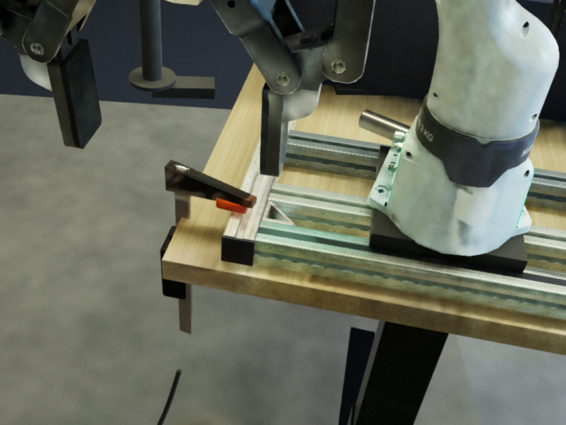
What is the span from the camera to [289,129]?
920mm

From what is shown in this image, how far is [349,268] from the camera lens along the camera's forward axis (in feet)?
2.455

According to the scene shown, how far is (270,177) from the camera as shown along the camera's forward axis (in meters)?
0.828

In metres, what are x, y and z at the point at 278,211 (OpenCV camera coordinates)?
(-0.006, -0.001, 0.780)

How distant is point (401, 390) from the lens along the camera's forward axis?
87.9 cm

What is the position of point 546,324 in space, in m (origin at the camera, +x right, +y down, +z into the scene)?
(0.288, 0.122, 0.722)

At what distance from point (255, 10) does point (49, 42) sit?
76 mm

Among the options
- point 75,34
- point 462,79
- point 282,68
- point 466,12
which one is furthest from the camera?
point 462,79

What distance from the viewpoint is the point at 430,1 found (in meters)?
0.952

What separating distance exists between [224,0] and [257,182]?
2.097ft

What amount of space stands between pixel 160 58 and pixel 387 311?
54.8cm

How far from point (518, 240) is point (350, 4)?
0.605m

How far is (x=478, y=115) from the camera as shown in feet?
2.049

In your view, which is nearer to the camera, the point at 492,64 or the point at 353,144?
the point at 492,64

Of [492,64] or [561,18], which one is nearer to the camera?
[492,64]

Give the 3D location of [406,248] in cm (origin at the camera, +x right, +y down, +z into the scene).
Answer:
(13.8, 4.0, 73.2)

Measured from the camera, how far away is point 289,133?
91.1 cm

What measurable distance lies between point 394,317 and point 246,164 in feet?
1.006

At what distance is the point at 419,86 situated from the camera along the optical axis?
3.469 feet

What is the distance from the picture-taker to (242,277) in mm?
745

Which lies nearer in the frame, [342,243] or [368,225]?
[342,243]

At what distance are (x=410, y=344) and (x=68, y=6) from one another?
2.275 ft

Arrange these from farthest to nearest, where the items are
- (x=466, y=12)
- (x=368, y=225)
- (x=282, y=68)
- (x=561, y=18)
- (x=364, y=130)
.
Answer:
1. (x=364, y=130)
2. (x=368, y=225)
3. (x=561, y=18)
4. (x=466, y=12)
5. (x=282, y=68)
